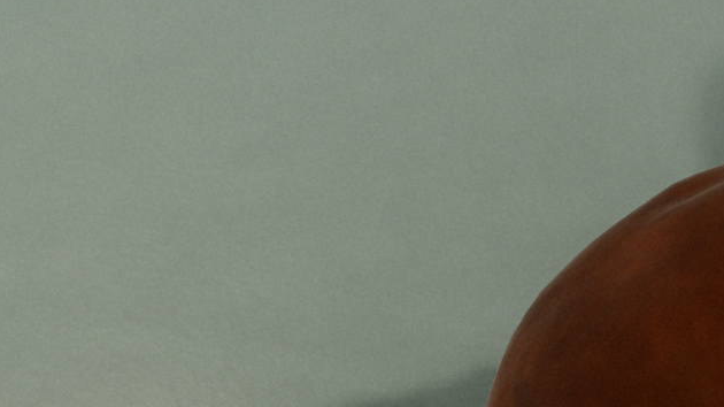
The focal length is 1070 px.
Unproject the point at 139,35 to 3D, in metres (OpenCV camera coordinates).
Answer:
(-0.050, -0.038, 0.241)

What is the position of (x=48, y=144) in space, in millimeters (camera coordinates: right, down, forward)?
(-70, -14, 245)

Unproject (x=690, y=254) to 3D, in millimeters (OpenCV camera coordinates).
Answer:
(27, 4, 87)

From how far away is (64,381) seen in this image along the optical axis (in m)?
0.246

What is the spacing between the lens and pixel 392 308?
0.776ft

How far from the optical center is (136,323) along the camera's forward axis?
9.60 inches

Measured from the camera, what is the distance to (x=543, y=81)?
23.1 centimetres

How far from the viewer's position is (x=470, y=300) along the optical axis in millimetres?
234

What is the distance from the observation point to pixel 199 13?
24.0 cm

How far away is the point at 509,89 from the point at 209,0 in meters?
0.070

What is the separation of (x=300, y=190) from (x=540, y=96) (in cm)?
5.7

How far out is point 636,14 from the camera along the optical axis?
22.8cm

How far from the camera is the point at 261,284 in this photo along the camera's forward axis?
0.787ft

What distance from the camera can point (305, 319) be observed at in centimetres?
23.9
